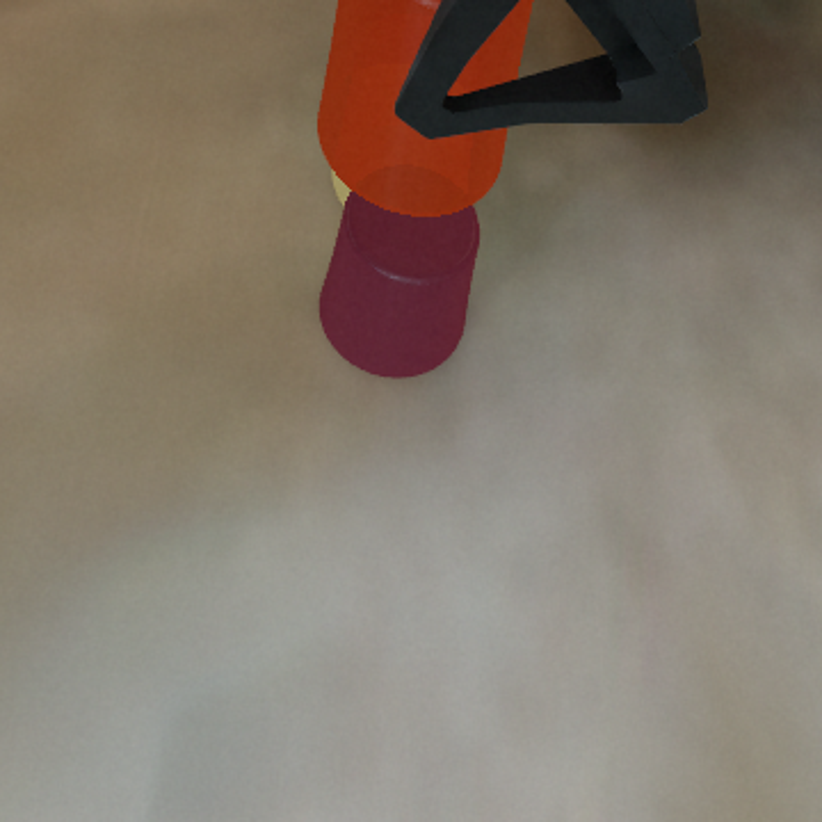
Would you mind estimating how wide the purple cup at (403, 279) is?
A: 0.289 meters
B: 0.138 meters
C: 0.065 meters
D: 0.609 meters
C
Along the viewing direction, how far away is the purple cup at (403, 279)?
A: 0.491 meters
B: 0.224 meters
B
